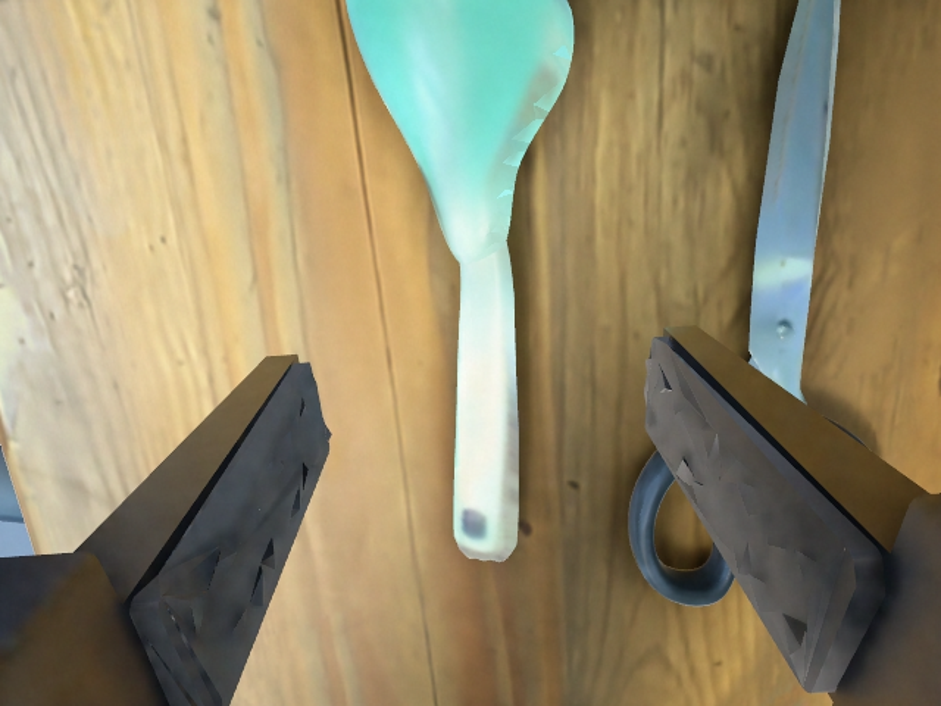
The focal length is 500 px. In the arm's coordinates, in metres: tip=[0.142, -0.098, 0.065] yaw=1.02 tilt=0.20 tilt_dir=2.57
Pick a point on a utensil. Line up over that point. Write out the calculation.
Utensil: at (477, 83)
Going straight down, the gripper lands at: (476, 332)
Offset right in the image ≈ 0.004 m
Offset up in the image ≈ 0.051 m
Image right, in the arm's axes = (cos(yaw), sin(yaw)) = (cos(1.02), sin(1.02)) = (0.523, 0.852)
Image up, in the arm's axes = (-sin(yaw), cos(yaw)) = (-0.852, 0.523)
Move = offset right × image right + offset up × image up = 0.004 × (0.523, 0.852) + 0.051 × (-0.852, 0.523) = (-0.041, 0.030) m
Goal = tip + move = (0.142, -0.098) + (-0.041, 0.030) = (0.101, -0.068) m
Distance to move = √((-0.041)² + 0.030²) = 0.051 m
Lined up before the move (within 0.02 m)? 0.051 ≥ 0.02, so no
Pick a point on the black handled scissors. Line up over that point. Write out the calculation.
Black handled scissors: at (788, 299)
Going straight down, the gripper lands at: (476, 332)
Offset right in the image ≈ 0.077 m
Offset up in the image ≈ 0.001 m
Image right, in the arm's axes = (cos(yaw), sin(yaw)) = (cos(1.02), sin(1.02)) = (0.523, 0.852)
Image up, in the arm's axes = (-sin(yaw), cos(yaw)) = (-0.852, 0.523)
Move = offset right × image right + offset up × image up = 0.077 × (0.523, 0.852) + 0.001 × (-0.852, 0.523) = (0.039, 0.066) m
Goal = tip + move = (0.142, -0.098) + (0.039, 0.066) = (0.181, -0.032) m
Distance to move = √(0.039² + 0.066²) = 0.077 m
Lined up before the move (within 0.02 m)? 0.077 ≥ 0.02, so no
